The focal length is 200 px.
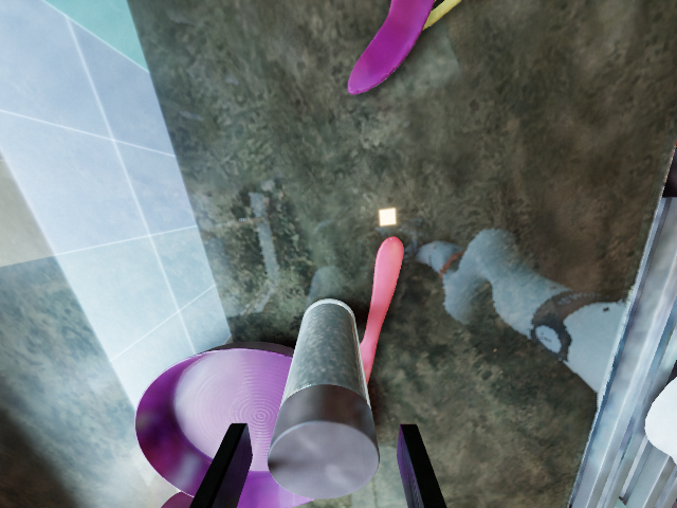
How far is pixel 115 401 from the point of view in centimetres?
18.3

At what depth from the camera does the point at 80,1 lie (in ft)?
0.358

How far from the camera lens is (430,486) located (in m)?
0.065

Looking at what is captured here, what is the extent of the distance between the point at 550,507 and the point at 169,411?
0.439 m

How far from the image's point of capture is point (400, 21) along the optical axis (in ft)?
0.351

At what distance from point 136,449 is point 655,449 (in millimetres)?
583

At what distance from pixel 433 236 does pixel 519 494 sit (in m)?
0.332

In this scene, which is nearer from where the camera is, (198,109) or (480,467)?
(198,109)

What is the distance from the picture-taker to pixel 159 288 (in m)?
0.154

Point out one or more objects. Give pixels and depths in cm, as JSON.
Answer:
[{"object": "purple utensil", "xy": [381, 67], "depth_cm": 11.4}, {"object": "shaker", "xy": [330, 344], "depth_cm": 10.8}, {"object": "plastic knife", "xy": [368, 346], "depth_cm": 16.6}]

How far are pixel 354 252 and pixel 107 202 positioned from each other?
17.3 cm

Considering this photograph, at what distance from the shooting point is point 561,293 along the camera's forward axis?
0.536 ft

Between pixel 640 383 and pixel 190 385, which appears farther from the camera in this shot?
pixel 640 383

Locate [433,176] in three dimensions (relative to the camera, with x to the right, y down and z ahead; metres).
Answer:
(0.064, -0.053, 0.137)

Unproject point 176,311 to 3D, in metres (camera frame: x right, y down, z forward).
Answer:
(-0.129, 0.046, 0.160)

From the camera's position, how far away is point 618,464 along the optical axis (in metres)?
0.242

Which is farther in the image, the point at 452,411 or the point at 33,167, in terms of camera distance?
the point at 452,411

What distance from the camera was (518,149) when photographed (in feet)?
0.439
